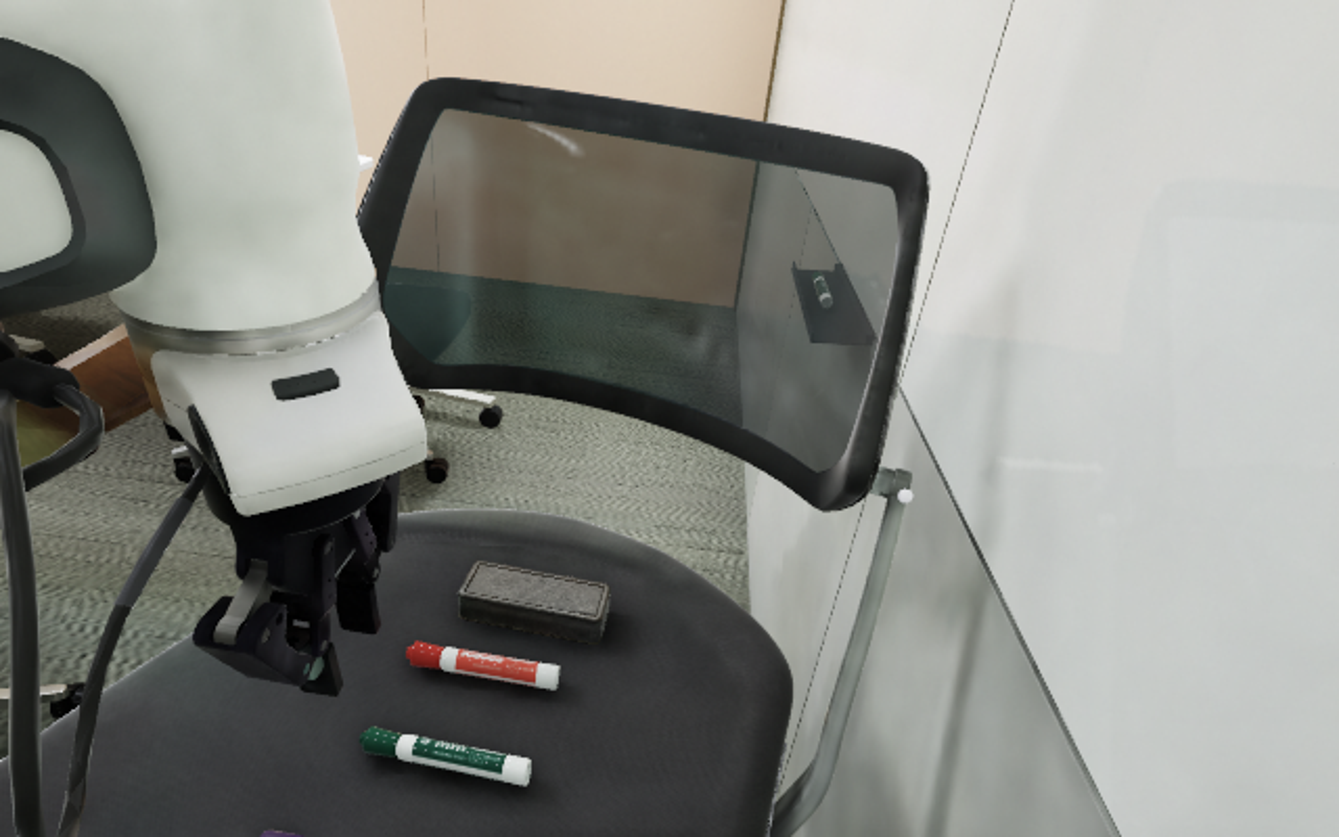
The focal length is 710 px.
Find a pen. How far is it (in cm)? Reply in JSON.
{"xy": [515, 773], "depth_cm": 47.3}
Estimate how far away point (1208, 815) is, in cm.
29.1
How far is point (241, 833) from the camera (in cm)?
43.9
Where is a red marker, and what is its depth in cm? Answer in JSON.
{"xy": [461, 655], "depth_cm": 55.4}
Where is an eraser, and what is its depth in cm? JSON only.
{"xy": [498, 593], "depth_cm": 60.9}
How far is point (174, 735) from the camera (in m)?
0.482
